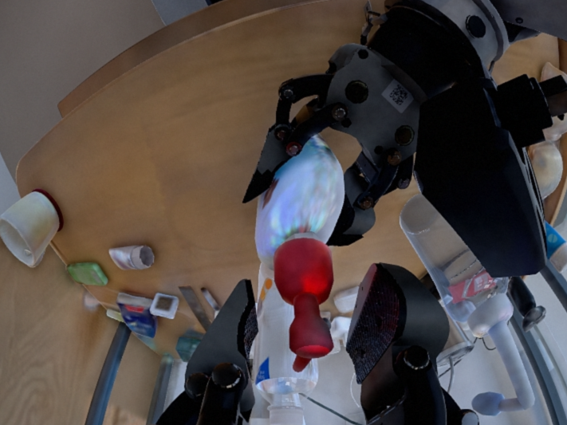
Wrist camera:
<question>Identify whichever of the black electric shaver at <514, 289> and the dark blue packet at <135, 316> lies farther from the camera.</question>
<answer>the dark blue packet</answer>
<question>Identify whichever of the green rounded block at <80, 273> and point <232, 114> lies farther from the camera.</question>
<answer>the green rounded block at <80, 273></answer>
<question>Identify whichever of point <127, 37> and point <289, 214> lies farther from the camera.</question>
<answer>point <127, 37></answer>
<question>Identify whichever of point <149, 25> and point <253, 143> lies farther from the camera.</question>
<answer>point <149, 25></answer>
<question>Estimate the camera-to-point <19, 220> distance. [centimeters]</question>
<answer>roughly 20.3 cm</answer>
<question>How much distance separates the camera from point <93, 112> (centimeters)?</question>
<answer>roughly 21.0 cm</answer>
